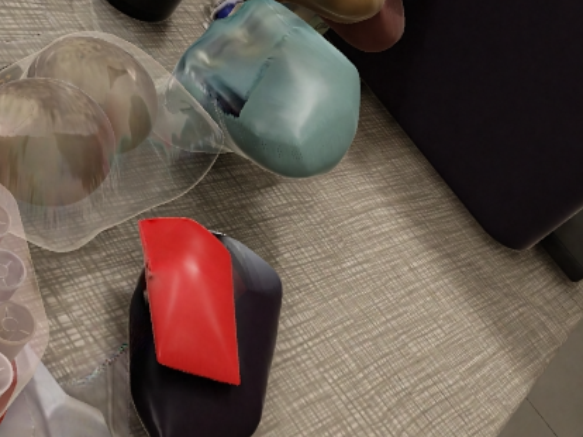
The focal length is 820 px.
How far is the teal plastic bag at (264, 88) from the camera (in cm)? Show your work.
Actual span ≈ 12.0 cm
Opposite edges: (203, 34), (342, 157)
Span in pixels = √((342 − 203)² + (157 − 34)²) = 186 px
Distance from the camera = focal length × actual span / span in pixels = 820 × 12.0 / 186 = 52.9 cm
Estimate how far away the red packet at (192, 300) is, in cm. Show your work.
Actual span ≈ 4.5 cm
Opposite edges: (149, 307), (233, 295)
Span in pixels = √((233 − 149)² + (307 − 295)²) = 85 px
Distance from the camera = focal length × actual span / span in pixels = 820 × 4.5 / 85 = 43.4 cm
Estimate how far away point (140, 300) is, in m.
0.437
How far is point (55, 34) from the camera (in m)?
0.558
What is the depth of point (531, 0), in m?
0.681
